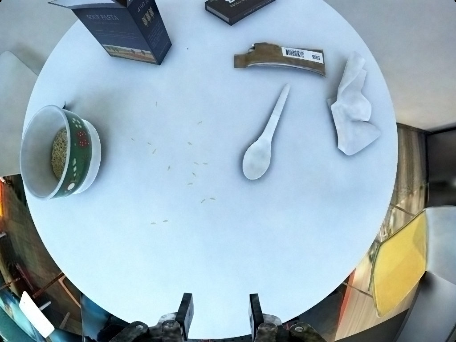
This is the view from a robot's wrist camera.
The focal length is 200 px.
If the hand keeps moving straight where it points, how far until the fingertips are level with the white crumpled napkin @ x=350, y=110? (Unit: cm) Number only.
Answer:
10.2
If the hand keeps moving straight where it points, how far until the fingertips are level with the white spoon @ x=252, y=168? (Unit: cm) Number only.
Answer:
10.9
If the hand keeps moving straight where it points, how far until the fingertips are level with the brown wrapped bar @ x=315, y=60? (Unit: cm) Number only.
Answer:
10.1
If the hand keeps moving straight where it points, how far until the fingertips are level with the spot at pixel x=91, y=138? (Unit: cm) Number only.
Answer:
7.2
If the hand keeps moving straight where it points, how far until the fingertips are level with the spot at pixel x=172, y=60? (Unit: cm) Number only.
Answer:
11.5
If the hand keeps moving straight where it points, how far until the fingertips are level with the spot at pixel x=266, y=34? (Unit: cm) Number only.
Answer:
11.8
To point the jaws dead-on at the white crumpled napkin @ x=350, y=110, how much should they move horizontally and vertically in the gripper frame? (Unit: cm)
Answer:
18.8 right; 20.0 up
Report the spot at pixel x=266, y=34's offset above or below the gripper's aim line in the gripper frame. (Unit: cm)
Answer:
33.0 up
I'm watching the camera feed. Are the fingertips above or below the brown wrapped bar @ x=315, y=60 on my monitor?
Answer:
below
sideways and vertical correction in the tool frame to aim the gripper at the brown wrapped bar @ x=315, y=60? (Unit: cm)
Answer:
13.8 right; 27.6 up
